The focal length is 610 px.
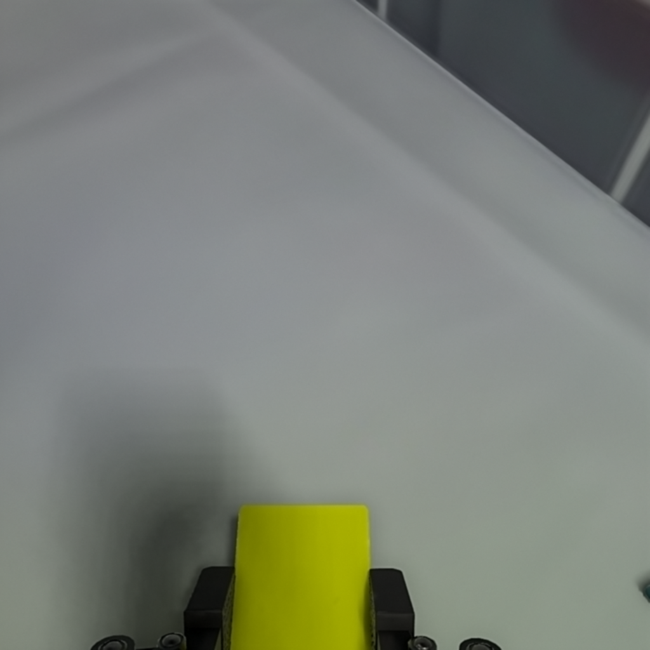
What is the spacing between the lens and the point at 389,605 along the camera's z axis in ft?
0.397

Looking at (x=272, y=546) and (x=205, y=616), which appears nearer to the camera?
(x=205, y=616)

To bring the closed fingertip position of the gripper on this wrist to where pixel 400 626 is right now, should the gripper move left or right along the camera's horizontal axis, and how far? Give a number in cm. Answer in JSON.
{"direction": "right", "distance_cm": 2.0}

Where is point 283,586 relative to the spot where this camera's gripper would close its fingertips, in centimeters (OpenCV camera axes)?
(-0.4, -0.5, 0.1)

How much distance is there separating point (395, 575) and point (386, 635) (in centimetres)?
1.6

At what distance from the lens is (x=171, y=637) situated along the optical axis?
110mm

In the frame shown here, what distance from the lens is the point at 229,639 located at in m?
0.128

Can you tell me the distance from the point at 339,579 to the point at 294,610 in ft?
0.038

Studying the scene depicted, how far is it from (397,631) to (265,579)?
3.2 cm

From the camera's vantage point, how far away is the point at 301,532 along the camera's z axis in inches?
5.57

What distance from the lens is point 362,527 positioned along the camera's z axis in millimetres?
142

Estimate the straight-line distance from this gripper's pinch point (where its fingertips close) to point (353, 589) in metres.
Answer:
0.012

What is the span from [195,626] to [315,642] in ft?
0.086

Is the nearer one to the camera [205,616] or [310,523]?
[205,616]

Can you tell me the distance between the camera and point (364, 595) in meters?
0.134

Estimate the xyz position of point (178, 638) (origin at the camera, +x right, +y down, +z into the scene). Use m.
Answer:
(-0.026, 0.056, 0.110)

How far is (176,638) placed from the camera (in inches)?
4.33

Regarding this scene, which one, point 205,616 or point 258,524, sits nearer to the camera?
point 205,616

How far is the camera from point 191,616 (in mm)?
119

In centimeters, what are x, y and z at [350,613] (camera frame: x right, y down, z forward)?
(0.6, 6.2, 13.2)

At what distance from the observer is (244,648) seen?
0.129 m

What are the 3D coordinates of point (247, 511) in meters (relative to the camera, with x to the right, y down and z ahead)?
(-0.018, 0.044, 0.144)

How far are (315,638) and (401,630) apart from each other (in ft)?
0.069
